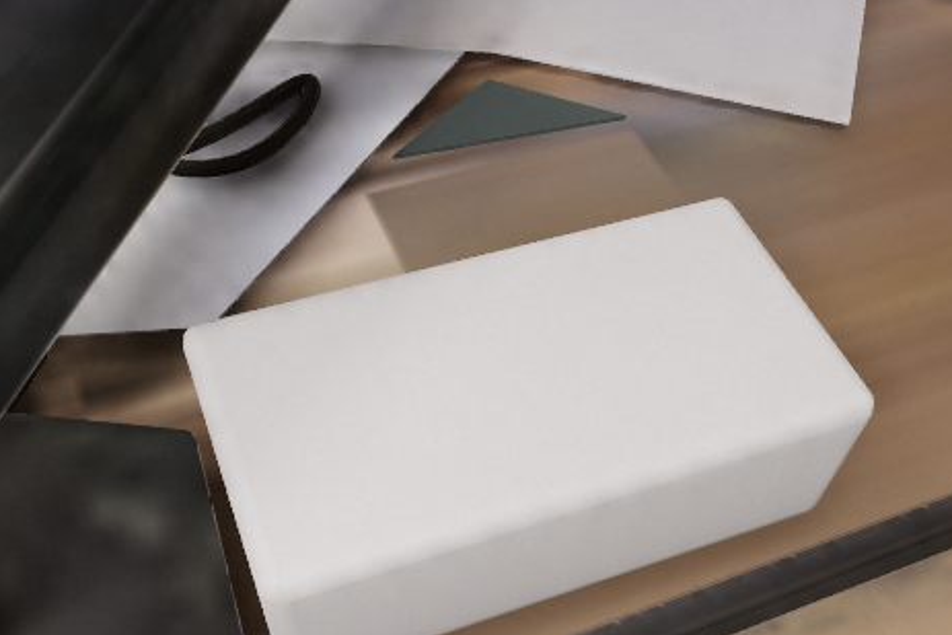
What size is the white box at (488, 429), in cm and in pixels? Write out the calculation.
Physical size: about 13.7 cm
Edge pixels: (232, 508), (822, 328)
Apparent size = sqrt((822 - 232)^2 + (508 - 328)^2) = 617 px
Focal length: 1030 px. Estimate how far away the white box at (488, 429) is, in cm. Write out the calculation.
Depth = focal length * physical size / apparent size = 1030 * 13.7 / 617 = 22.9 cm
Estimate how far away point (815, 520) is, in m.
0.27
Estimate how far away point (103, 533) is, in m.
0.23
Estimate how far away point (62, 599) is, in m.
0.22
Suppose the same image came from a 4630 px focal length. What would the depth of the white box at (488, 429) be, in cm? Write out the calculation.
Depth = focal length * physical size / apparent size = 4630 * 13.7 / 617 = 102.8 cm
